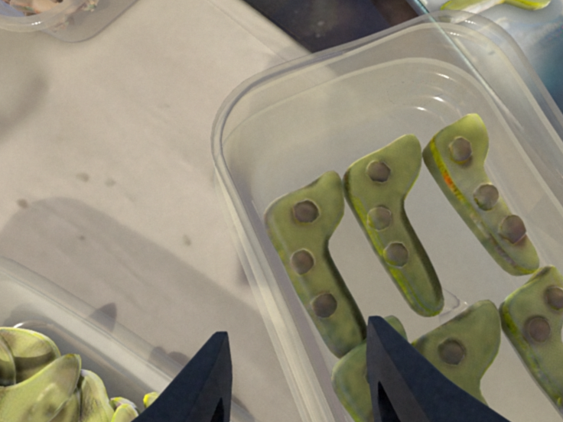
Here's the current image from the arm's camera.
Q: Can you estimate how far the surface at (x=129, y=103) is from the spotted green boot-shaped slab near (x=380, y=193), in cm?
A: 14.7 centimeters
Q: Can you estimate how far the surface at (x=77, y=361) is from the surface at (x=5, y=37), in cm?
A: 19.2 centimeters
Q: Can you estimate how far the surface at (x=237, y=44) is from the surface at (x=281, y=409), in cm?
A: 19.2 centimeters
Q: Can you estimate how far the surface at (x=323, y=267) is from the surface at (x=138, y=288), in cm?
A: 9.3 centimeters
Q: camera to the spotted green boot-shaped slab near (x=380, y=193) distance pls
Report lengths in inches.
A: 7.1 inches
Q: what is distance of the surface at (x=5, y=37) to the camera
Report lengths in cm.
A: 26.3 centimeters
